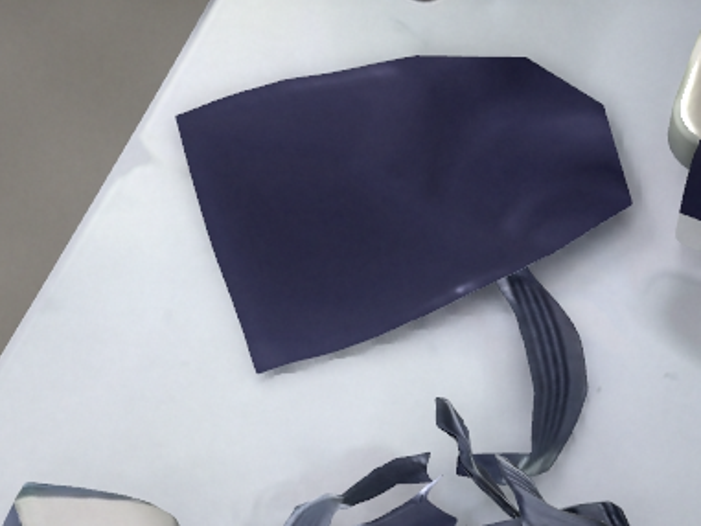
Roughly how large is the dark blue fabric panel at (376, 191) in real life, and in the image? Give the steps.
Actual span ≈ 17.9 cm
Opposite edges: (211, 247), (606, 115)
Apparent span = sqrt((606 - 211)^2 + (247 - 115)^2) = 416 px
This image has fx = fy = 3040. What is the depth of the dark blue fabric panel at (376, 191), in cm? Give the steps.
Distance from the camera = focal length * actual span / apparent span = 3040 * 17.9 / 416 = 130.8 cm
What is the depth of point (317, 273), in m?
1.27
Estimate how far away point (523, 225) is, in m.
1.26
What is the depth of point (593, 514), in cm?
113.0
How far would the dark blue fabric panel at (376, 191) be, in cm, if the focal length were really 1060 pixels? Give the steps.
Distance from the camera = focal length * actual span / apparent span = 1060 * 17.9 / 416 = 45.6 cm
